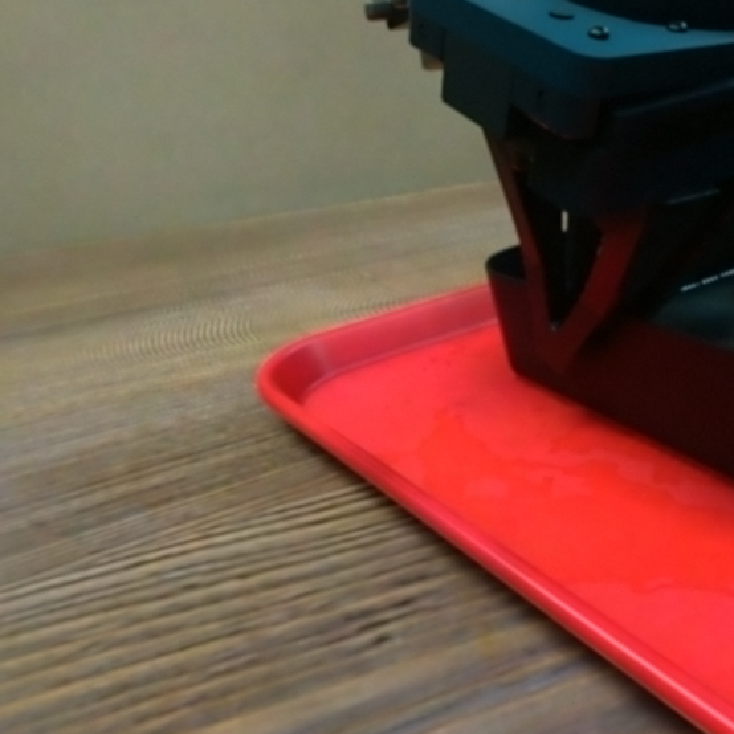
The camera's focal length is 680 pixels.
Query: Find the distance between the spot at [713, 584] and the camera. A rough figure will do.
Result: 15 cm
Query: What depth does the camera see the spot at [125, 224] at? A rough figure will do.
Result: 65 cm
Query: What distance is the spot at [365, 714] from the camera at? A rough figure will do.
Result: 13 cm
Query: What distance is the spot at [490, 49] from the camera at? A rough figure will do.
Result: 14 cm
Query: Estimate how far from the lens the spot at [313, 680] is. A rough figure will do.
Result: 14 cm
